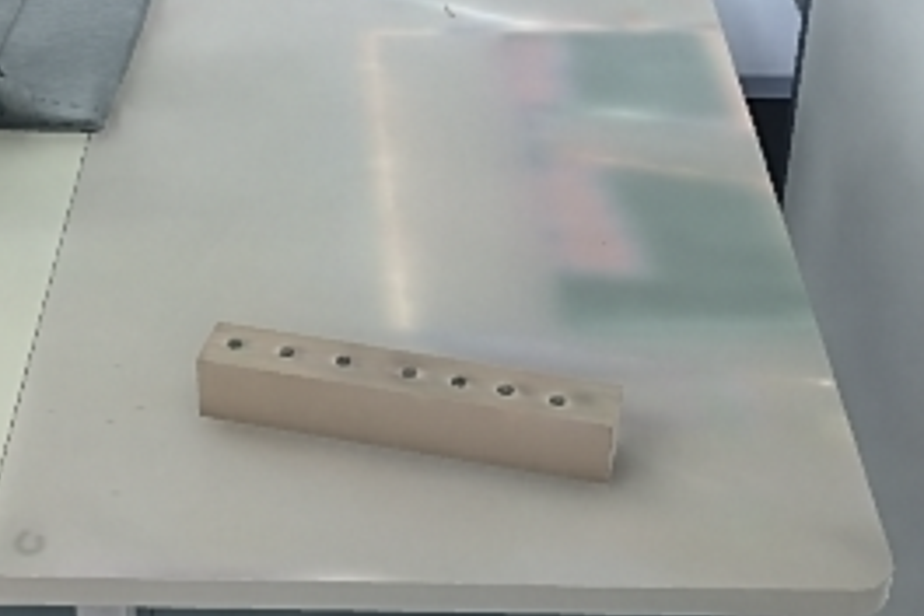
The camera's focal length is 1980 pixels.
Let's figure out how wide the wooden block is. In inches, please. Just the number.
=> 1.8
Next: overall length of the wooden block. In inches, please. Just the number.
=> 7.7
